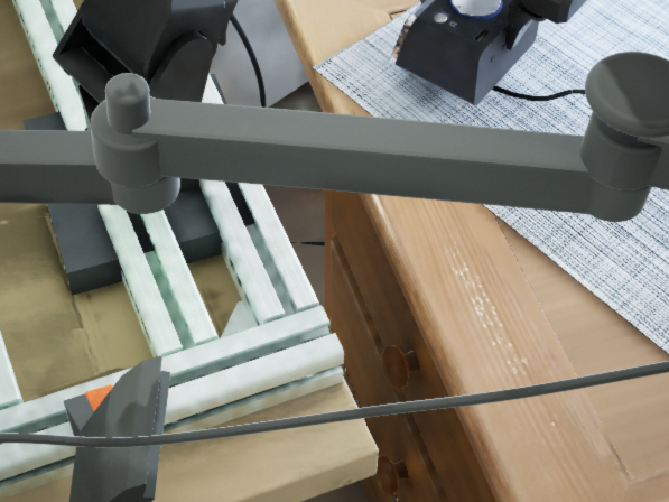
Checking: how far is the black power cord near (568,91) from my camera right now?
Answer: 108.0 cm
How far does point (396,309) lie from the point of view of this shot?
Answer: 121.1 cm
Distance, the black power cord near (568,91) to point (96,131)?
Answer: 65.0 cm
